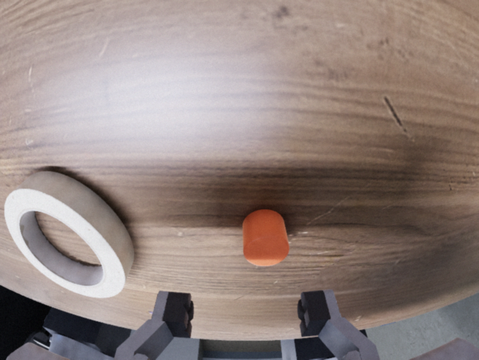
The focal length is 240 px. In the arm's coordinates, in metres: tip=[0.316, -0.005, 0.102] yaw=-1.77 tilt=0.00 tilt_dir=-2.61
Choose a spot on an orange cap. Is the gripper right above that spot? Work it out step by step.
Orange cap: pixel (260, 252)
Where the gripper would land: (244, 252)
Offset right in the picture ≈ 0.008 m
Offset up in the picture ≈ 0.000 m
Picture right, in the arm's axes = (cos(yaw), sin(yaw)) = (cos(-1.77), sin(-1.77)) = (-0.198, -0.980)
Picture up, in the arm's axes = (-sin(yaw), cos(yaw)) = (0.980, -0.198)
Move = offset right · picture right + offset up · picture up = 0.008 · (-0.198, -0.980) + 0.000 · (0.980, -0.198) = (-0.002, -0.008) m
New position = tip + move = (0.316, -0.005) + (-0.002, -0.008) = (0.314, -0.013) m
Distance to move = √((-0.002)² + (-0.008)²) = 0.008 m
Lined up (within 0.02 m)? 0.008 < 0.02, so yes
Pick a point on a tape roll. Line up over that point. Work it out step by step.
Tape roll: pixel (99, 222)
Where the gripper would land: (244, 252)
Offset right in the picture ≈ -0.090 m
Offset up in the picture ≈ 0.013 m
Picture right, in the arm's axes = (cos(yaw), sin(yaw)) = (cos(-1.77), sin(-1.77)) = (-0.198, -0.980)
Picture up, in the arm's axes = (-sin(yaw), cos(yaw)) = (0.980, -0.198)
Move = offset right · picture right + offset up · picture up = -0.090 · (-0.198, -0.980) + 0.013 · (0.980, -0.198) = (0.031, 0.086) m
New position = tip + move = (0.316, -0.005) + (0.031, 0.086) = (0.347, 0.081) m
Distance to move = √(0.031² + 0.086²) = 0.091 m
Lined up to begin with (within 0.02 m)? 0.091 ≥ 0.02, so no
